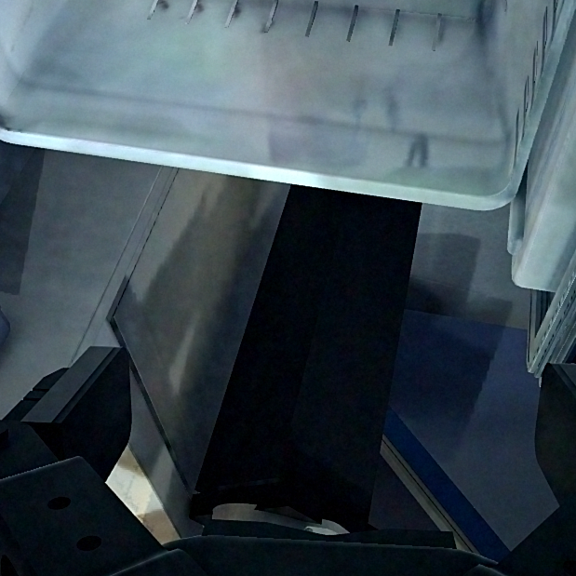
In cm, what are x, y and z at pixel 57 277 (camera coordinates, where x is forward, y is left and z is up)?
(50.0, 16.1, 0.7)

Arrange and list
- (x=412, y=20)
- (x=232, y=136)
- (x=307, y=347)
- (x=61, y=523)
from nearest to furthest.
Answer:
(x=61, y=523) → (x=232, y=136) → (x=412, y=20) → (x=307, y=347)

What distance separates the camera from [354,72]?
0.46m

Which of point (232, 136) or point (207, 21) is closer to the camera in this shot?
point (232, 136)

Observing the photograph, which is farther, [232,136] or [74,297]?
[74,297]

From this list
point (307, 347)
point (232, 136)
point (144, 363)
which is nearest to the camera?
point (232, 136)

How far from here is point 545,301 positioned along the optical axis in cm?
43.4

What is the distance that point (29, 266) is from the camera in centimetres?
50.7

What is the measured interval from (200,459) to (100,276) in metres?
0.46

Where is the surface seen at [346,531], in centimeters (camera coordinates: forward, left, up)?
(73.8, -6.0, -25.1)

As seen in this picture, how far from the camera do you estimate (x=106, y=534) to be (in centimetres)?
7.7

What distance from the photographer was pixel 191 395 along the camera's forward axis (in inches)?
31.96

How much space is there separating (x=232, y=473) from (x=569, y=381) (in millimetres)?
684

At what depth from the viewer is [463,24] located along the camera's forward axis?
0.48 m

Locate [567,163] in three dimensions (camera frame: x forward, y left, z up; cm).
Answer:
(31.4, -12.2, 5.5)

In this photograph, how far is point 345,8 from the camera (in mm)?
494

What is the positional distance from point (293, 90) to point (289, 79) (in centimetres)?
1.1

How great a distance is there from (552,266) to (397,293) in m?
0.58

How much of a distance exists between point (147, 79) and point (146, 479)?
1.186 feet

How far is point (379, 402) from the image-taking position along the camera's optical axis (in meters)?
0.86

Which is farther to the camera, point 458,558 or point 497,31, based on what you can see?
point 497,31

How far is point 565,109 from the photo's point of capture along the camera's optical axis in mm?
320

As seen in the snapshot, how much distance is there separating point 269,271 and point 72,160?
1.456 ft
